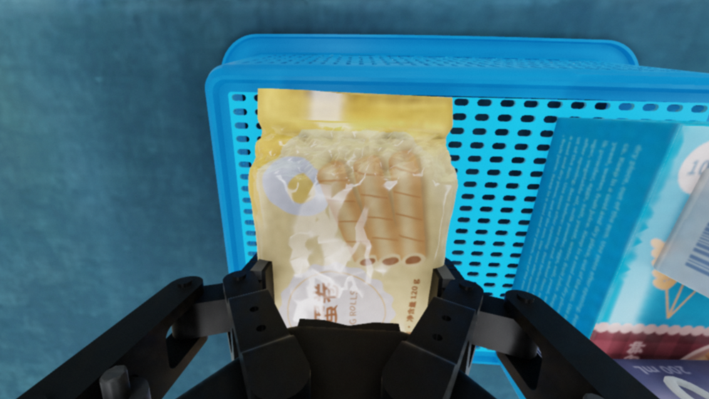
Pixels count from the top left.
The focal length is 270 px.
From where this photo was taken, how far away is the point at (667, 200)? A rough figure will do. 10 cm
What depth would a depth sensor at the camera report for the point at (416, 256)? A rough figure will do. 12 cm
As seen in the photo, which lies farther from the camera: the point at (604, 279) or the point at (495, 166)? the point at (495, 166)
